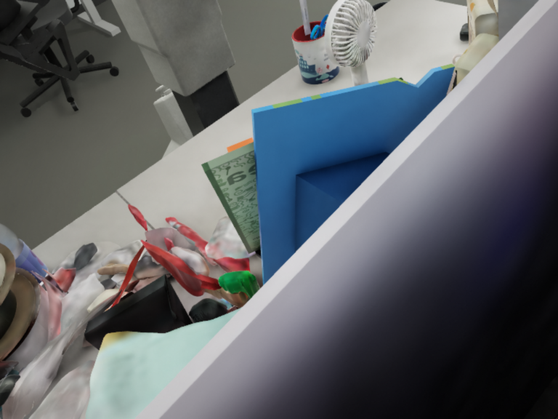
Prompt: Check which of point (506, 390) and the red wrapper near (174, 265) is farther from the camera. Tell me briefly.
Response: I'd go with point (506, 390).

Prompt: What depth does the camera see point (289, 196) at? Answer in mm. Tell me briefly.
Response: It's 539 mm away.

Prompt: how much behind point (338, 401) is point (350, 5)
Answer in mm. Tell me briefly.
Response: About 239 mm.

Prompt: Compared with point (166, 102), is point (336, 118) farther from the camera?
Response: no

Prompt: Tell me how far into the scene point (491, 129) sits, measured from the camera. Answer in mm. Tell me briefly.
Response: Roughly 529 mm from the viewpoint.

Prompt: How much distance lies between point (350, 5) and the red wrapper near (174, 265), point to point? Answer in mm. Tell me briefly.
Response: Somewhere around 468 mm.

